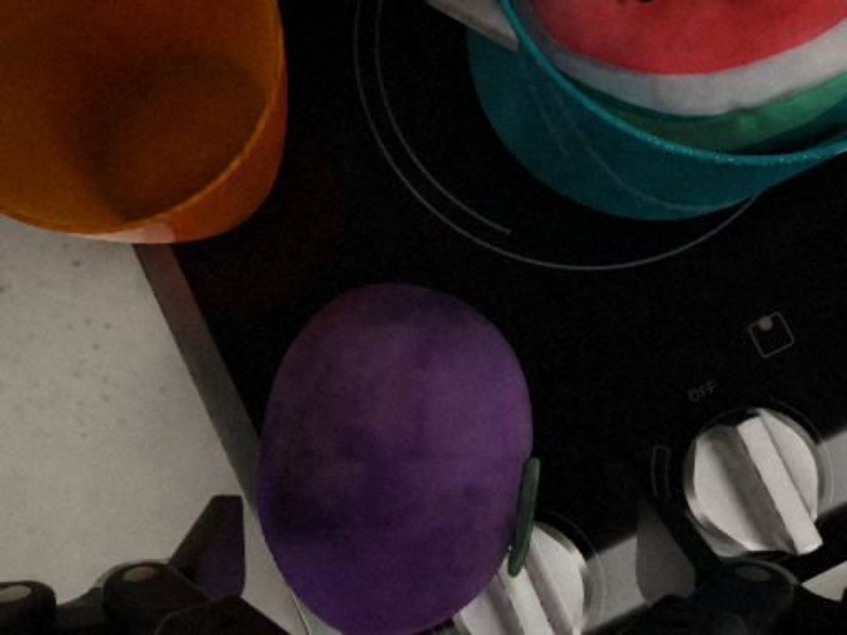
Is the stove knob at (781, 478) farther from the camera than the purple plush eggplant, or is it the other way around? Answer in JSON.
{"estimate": "stove knob"}
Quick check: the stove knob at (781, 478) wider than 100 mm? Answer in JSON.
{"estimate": false}
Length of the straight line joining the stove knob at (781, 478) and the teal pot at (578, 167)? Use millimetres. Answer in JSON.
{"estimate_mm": 100}
